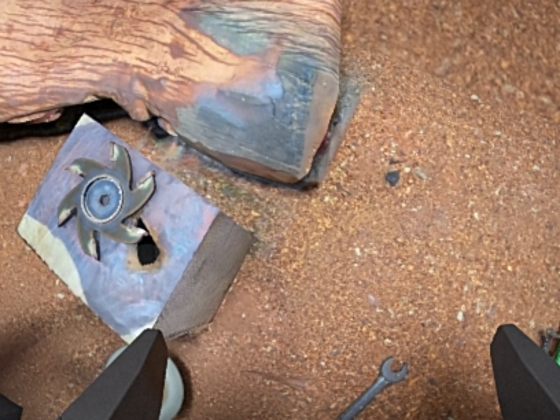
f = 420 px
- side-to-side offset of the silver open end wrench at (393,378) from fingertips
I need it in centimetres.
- Right: 9.1 cm
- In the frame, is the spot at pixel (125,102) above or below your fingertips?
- Above
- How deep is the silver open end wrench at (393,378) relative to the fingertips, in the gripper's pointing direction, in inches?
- Approx. 8.2 in
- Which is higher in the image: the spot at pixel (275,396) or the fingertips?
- The fingertips
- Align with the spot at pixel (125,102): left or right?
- Left
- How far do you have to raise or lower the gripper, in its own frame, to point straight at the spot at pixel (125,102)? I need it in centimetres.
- Down: 3.1 cm
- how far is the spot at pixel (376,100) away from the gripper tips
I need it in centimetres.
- Approx. 41.8 cm
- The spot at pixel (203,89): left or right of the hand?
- Left
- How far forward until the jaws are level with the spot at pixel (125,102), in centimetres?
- Approx. 29.4 cm
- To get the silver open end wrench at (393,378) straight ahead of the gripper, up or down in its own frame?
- Down
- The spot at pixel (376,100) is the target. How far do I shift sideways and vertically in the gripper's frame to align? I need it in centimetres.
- Right: 7.5 cm, then down: 7.1 cm
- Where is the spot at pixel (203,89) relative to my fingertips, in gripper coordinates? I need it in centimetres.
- Left: 9.4 cm, then down: 1.7 cm, then forward: 27.4 cm
